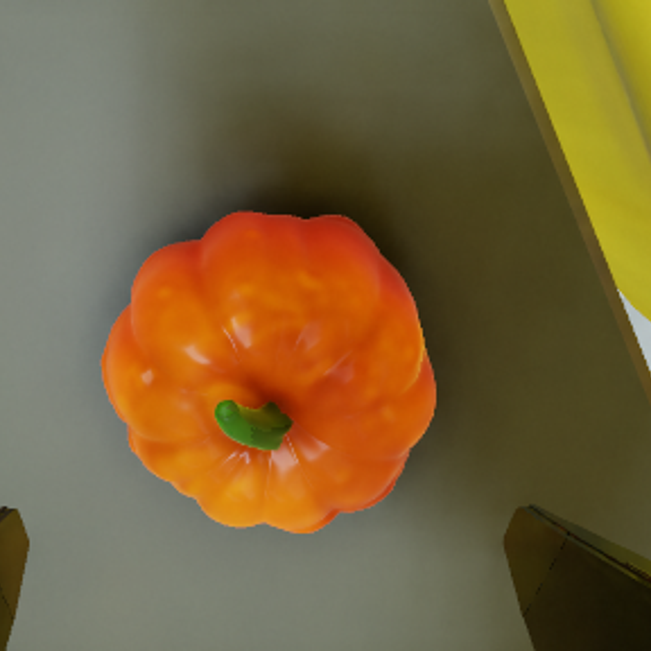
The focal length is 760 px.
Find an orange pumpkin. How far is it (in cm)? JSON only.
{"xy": [283, 369], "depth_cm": 16.5}
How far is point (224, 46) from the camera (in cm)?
18.2
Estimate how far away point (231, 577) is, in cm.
23.8
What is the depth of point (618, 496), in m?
0.226
